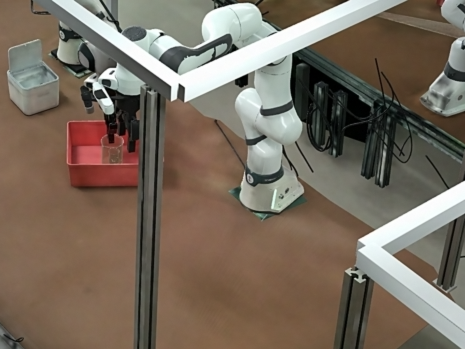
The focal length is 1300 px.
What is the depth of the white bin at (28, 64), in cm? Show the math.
True size ≈ 24.9 cm
Edge pixels: (21, 44), (42, 111)
Size in the image = sqrt((42 - 21)^2 + (111 - 44)^2) = 70 px
Depth = focal length * true size / size in the image = 1300 * 24.9 / 70 = 462.4 cm
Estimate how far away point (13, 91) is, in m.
4.652
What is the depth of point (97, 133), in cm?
449.4
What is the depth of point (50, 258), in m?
4.075
